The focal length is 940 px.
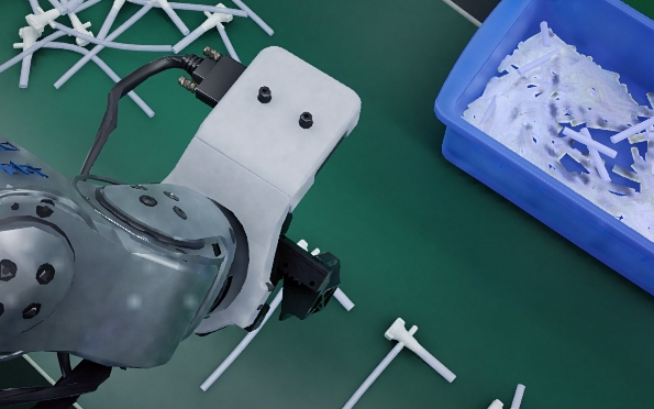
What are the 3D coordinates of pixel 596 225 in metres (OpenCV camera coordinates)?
(0.154, 0.012, 0.537)

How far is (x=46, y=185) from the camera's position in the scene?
0.866ft

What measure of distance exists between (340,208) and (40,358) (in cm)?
19.5

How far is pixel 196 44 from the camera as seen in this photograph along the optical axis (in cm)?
61.2

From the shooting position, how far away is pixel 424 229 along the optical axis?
0.572m

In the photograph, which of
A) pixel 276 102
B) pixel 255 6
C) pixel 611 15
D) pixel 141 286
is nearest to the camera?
pixel 141 286

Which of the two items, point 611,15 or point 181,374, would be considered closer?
point 181,374

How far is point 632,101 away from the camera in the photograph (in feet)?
1.976

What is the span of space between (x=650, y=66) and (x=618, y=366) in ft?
0.626

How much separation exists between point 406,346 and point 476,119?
151 mm

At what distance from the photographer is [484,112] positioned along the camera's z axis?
588 millimetres

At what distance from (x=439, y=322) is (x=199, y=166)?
0.741ft

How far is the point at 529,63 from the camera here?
599mm

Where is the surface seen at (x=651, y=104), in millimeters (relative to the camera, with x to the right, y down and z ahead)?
(212, -65, 617)

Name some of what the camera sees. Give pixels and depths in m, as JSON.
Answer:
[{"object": "thin white rod", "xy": [635, 129], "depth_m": 0.586}]

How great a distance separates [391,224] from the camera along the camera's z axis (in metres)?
0.572

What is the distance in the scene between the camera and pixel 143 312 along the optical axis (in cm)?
29.5

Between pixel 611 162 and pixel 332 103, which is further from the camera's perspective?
pixel 611 162
